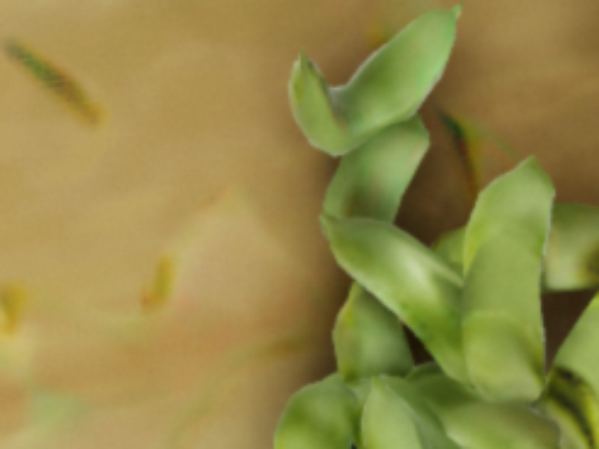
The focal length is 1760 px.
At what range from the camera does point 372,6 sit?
0.291m

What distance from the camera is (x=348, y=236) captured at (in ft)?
0.850

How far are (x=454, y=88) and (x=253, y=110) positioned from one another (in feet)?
0.109

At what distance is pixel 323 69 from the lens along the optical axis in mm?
289

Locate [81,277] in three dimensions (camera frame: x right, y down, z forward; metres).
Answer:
(-0.035, 0.009, 0.280)

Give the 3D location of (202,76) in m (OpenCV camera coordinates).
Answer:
(-0.016, -0.024, 0.287)

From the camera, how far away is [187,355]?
278 millimetres

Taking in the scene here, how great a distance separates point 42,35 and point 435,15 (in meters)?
0.066

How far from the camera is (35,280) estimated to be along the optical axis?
0.279 metres

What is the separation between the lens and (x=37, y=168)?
283 mm

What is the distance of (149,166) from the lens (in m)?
0.284

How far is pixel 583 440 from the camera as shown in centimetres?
25.0

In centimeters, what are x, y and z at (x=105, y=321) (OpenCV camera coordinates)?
(-3.1, 1.5, 27.8)

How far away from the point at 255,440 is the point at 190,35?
67 millimetres

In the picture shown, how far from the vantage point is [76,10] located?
28.9 centimetres
